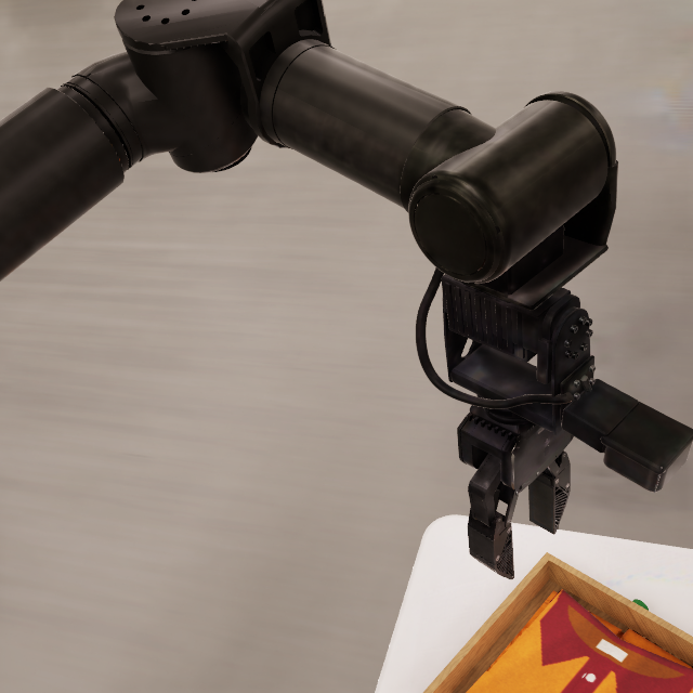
**What's the distance from my viewpoint to the spot at (315, 373)?**
The camera is 8.2 ft from the spot at (315, 373).

**Which sits further from the lens, the spot at (553, 499) or the spot at (233, 434)?**
I think the spot at (233, 434).

**Please report the distance between the lens and the spot at (442, 482).**
Maybe 6.9 ft.

**What distance is there between the spot at (442, 482) and the spot at (472, 397)?**
Best guess: 5.0 ft.

